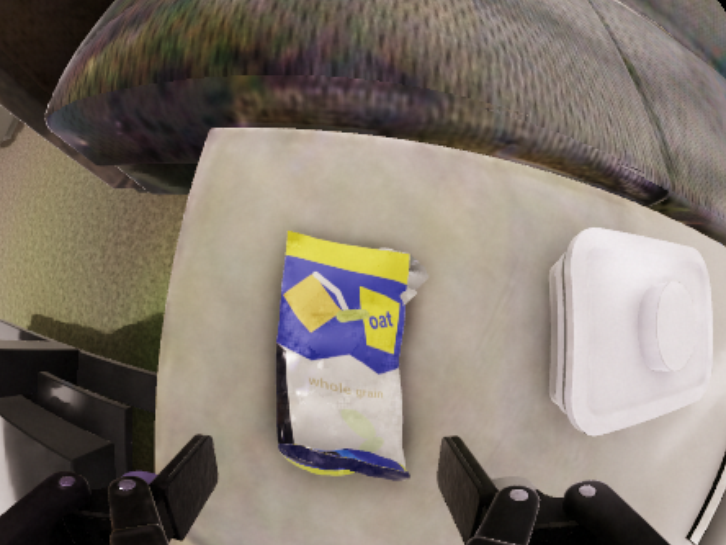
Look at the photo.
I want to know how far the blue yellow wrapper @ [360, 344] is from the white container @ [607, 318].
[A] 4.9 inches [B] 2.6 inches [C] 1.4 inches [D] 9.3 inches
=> A
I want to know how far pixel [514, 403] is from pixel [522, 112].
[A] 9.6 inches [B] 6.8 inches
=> A
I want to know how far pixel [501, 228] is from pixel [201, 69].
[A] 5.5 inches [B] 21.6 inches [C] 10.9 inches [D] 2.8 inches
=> C
